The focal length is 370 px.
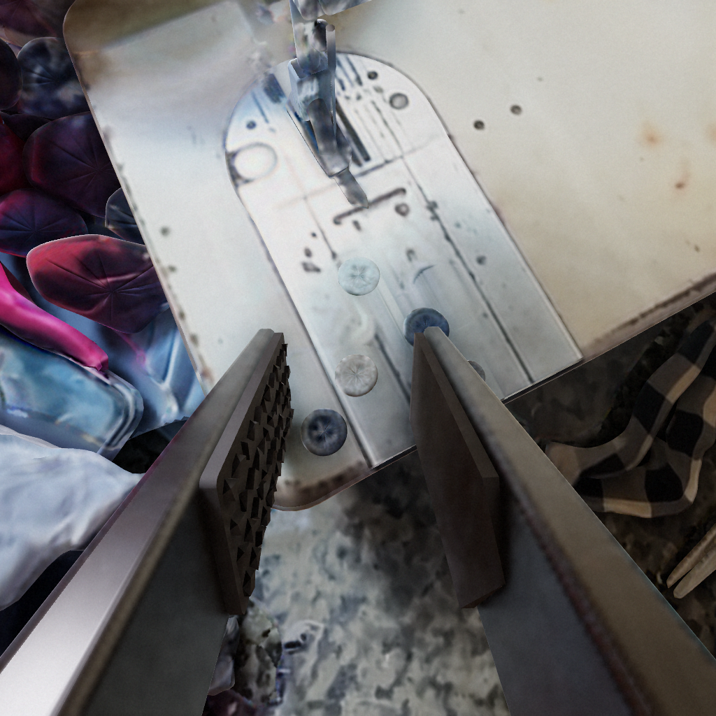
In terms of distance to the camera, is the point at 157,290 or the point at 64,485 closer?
the point at 64,485

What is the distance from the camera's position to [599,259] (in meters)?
0.108

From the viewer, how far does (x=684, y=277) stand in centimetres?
10.9

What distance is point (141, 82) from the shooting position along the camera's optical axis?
11.9 centimetres

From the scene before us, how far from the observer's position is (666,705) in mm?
23

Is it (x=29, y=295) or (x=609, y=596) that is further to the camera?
(x=29, y=295)

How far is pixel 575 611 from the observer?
30 mm

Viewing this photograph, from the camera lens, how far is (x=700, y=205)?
0.372 feet

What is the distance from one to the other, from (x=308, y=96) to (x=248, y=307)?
60 millimetres

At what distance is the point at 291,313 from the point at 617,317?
92 millimetres

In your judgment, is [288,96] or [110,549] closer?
[110,549]

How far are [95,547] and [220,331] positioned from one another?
2.92 inches

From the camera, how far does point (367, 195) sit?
0.362 feet

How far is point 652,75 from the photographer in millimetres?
121

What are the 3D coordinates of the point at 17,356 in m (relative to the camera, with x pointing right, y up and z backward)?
(-0.121, 0.000, -0.133)

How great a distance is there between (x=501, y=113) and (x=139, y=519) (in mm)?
139

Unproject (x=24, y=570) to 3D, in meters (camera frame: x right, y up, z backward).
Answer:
(-0.086, -0.055, -0.096)
